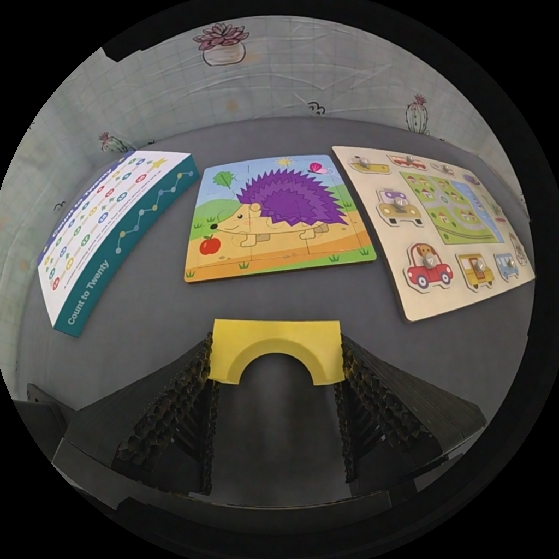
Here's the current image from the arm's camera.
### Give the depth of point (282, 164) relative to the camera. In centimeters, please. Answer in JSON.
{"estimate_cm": 19.0}

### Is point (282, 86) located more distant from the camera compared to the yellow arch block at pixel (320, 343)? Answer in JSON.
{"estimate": true}

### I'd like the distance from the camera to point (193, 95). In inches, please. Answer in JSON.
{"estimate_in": 8.4}

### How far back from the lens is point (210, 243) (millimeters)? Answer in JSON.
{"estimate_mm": 148}

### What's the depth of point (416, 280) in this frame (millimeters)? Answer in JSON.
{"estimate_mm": 125}

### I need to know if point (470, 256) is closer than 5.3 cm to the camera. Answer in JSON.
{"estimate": false}

